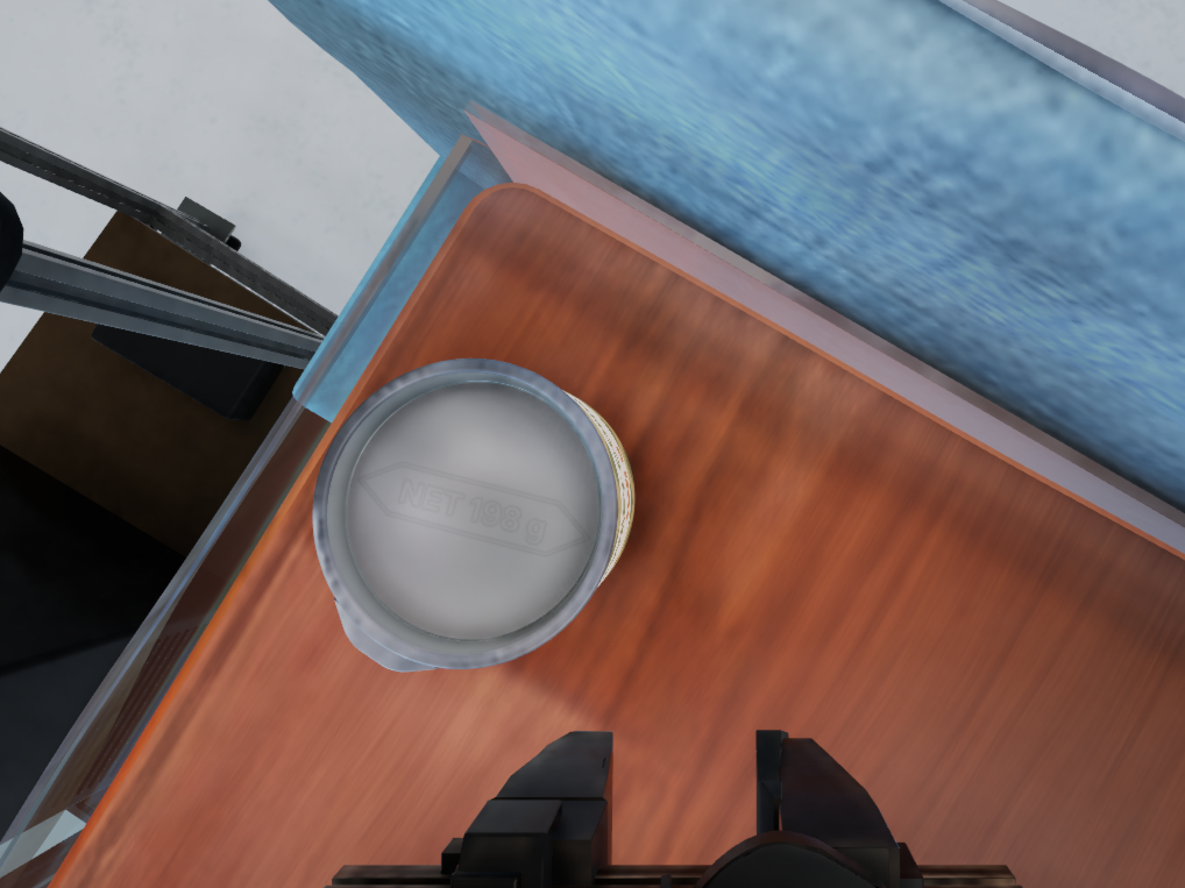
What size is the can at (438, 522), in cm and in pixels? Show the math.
True span ≈ 7.1 cm
Endpoints: (320, 562), (628, 459)
Span in the image = sqrt((628 - 320)^2 + (562 - 459)^2) = 325 px
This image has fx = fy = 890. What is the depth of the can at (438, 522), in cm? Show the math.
Distance from the camera = focal length * true span / span in the image = 890 * 7.1 / 325 = 19.4 cm
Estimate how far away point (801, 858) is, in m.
0.116
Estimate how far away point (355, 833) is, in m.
0.235
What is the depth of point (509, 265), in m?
0.252
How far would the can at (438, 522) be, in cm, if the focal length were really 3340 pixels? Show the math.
Distance from the camera = focal length * true span / span in the image = 3340 * 7.1 / 325 = 73.0 cm
